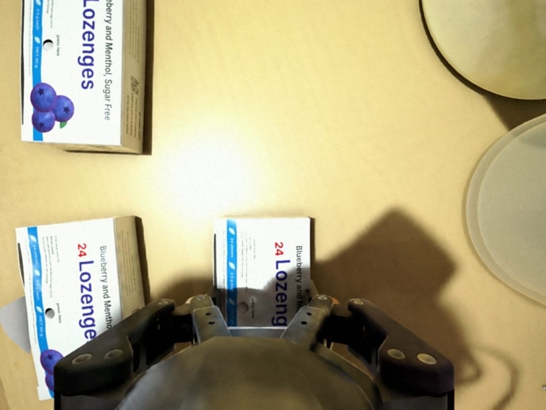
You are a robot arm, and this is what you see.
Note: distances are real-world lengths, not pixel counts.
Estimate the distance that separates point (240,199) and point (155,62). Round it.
Roughly 0.12 m.
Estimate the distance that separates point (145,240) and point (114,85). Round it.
Roughly 0.11 m.
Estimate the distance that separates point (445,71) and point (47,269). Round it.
Roughly 0.32 m.
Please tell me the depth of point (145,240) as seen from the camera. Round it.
I'd estimate 0.19 m.
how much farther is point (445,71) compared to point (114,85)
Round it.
Estimated 0.03 m.
